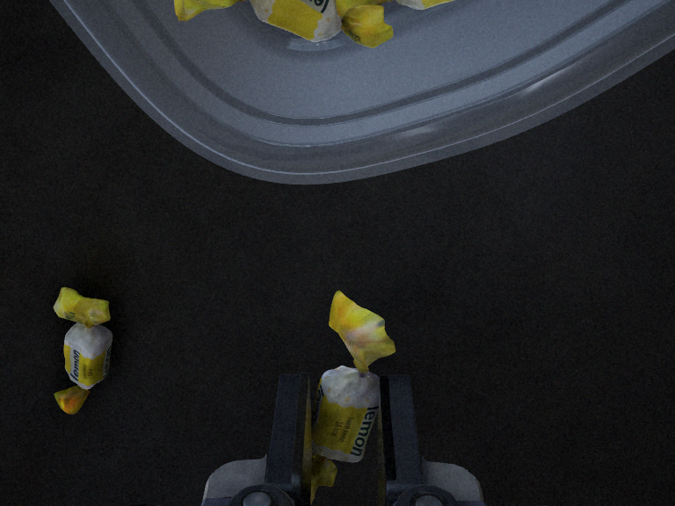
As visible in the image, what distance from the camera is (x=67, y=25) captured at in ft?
0.680

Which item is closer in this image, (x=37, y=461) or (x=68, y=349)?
(x=68, y=349)

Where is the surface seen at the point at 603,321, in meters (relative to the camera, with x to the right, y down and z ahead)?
(0.094, 0.024, 0.253)

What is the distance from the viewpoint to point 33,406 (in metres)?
0.273

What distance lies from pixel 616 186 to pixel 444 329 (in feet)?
0.248

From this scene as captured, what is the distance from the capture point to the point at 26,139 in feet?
0.733

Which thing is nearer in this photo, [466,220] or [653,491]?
[466,220]

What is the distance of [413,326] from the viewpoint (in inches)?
10.02

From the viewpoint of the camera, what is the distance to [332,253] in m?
0.241

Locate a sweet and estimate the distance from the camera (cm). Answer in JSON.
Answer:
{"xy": [353, 422], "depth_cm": 16.7}

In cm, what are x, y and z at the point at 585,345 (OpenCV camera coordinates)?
(9.0, 3.4, 25.8)

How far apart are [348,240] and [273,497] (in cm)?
12.2

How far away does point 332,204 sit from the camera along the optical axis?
233mm

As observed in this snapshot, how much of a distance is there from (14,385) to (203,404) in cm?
7.1

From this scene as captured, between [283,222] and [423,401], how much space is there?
0.090 metres

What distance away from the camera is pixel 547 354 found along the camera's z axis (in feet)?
0.852

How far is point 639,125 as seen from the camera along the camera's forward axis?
0.219m

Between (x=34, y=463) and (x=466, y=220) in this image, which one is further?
(x=34, y=463)
